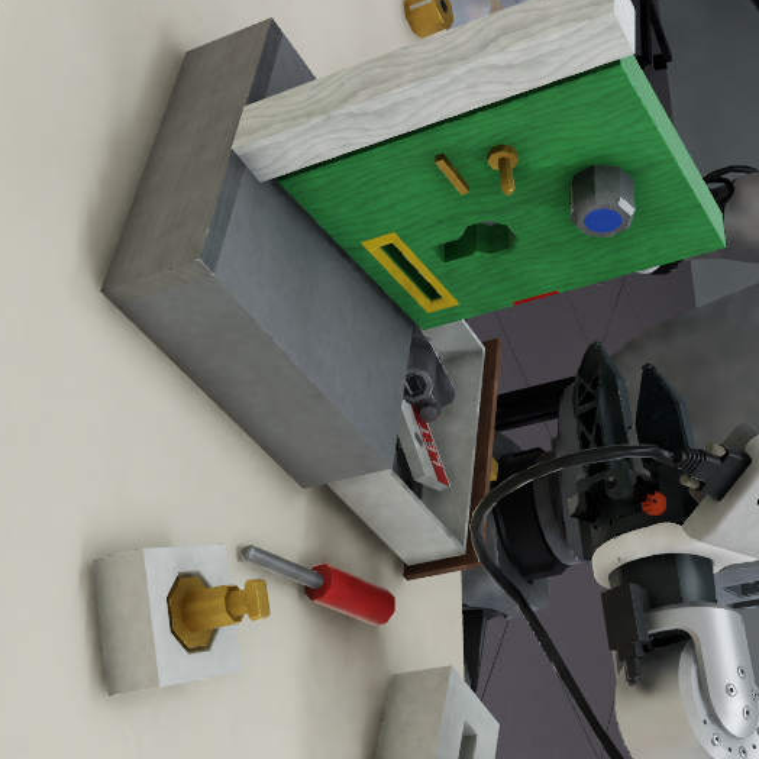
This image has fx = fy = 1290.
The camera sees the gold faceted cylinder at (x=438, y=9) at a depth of 86.9 cm.
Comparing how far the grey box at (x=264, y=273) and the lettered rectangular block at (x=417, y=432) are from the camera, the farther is the lettered rectangular block.
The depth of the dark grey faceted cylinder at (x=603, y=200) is 53.8 cm.
